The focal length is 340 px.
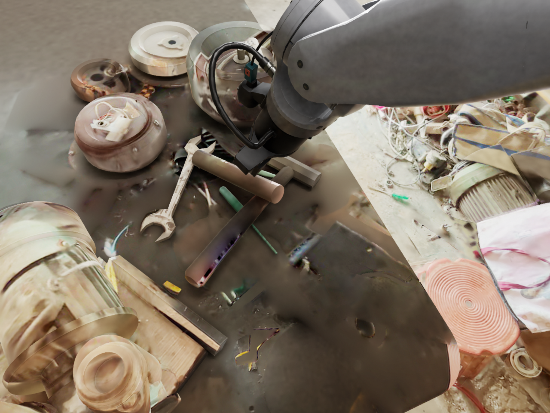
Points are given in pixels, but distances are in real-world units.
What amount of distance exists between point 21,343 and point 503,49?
0.463 m

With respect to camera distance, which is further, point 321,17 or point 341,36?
point 321,17

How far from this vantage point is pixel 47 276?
1.221 ft

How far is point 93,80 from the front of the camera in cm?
74.0

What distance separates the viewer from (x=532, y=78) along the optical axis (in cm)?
19.7

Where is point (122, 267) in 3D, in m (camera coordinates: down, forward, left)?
(0.092, 0.517, 0.231)

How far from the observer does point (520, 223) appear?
48.05 inches

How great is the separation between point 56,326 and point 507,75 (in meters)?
0.430

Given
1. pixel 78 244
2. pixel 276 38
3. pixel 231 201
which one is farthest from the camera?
pixel 231 201

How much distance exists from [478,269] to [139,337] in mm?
1174

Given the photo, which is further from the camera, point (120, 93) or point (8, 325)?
point (120, 93)

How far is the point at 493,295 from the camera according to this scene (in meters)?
1.164

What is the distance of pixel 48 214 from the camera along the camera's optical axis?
425 millimetres

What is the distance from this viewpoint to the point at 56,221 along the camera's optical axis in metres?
0.424

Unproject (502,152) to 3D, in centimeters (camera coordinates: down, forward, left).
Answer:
(-23.5, 147.4, -98.4)

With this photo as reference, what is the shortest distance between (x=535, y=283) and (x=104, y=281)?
1316 mm

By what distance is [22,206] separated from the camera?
0.417 metres
